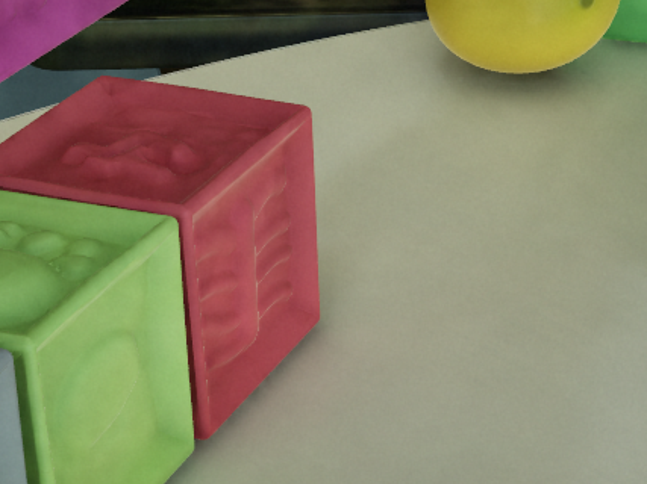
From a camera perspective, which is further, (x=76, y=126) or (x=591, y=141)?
(x=591, y=141)

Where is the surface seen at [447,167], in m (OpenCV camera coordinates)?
(0.033, -0.020, 0.518)

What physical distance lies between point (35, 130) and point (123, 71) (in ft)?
3.60

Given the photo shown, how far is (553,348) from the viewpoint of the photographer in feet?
1.39

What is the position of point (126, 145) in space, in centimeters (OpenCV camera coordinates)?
(-4.2, -2.0, 40.6)

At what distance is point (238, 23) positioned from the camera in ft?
2.45

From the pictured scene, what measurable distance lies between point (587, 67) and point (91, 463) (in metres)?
0.27

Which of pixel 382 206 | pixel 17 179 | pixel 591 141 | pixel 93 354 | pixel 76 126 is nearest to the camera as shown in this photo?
pixel 93 354

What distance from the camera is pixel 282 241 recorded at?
42.2 centimetres

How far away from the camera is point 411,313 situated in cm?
44.2

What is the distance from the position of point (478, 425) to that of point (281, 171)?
70 millimetres

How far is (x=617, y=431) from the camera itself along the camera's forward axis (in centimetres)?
39.2

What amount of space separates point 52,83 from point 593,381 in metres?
1.16

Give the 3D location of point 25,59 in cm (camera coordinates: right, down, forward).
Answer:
(-5.0, -3.0, 31.9)

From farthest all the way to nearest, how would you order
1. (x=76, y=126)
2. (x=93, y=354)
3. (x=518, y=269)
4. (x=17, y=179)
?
(x=518, y=269), (x=76, y=126), (x=17, y=179), (x=93, y=354)

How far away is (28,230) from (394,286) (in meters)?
0.11

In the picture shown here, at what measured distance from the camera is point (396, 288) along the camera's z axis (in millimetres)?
454

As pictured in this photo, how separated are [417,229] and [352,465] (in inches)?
4.38

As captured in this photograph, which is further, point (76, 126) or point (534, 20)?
point (534, 20)

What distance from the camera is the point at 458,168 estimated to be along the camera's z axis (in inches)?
20.34

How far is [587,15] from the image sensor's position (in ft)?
1.80

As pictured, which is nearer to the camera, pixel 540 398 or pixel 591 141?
pixel 540 398

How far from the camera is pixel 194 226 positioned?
0.38 meters
